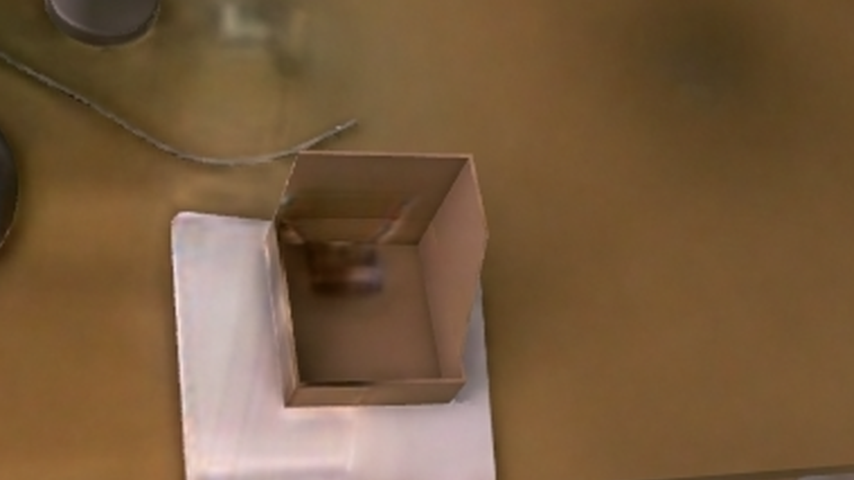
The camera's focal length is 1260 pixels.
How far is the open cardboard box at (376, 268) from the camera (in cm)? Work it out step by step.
True size ~ 18.7 cm
Opposite edges: (376, 151), (376, 405)
Size in the image = 405 - 151 = 254 px
Depth = focal length * true size / size in the image = 1260 * 18.7 / 254 = 92.8 cm
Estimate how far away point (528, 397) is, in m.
0.995
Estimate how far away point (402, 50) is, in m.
1.130
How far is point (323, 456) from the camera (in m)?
0.923
